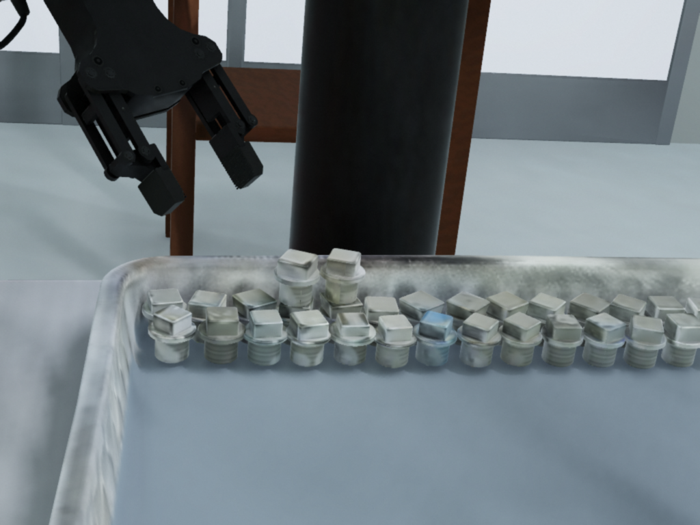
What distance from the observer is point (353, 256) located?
2.008 feet

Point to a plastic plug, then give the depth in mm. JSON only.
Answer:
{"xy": [340, 264], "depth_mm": 605}

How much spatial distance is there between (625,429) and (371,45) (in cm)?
35.7

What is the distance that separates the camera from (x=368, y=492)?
0.497 m

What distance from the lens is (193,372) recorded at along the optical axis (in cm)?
58.8

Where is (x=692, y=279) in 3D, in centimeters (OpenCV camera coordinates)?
(22.4, 1.1, 67.6)

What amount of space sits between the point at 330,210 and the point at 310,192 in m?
0.024

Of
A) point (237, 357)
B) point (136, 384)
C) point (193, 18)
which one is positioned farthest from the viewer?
point (193, 18)

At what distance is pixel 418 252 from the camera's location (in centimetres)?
86.6

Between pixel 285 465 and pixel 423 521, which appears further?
pixel 285 465

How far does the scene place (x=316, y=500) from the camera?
1.606 feet

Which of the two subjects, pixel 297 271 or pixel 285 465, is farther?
pixel 297 271

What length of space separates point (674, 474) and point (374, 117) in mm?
378

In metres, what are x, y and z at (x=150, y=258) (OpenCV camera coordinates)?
(-0.121, -0.002, 0.628)

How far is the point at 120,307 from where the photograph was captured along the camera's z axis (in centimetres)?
57.1

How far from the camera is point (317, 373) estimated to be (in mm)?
599

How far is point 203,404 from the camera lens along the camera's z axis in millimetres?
559

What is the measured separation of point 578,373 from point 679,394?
0.193 ft
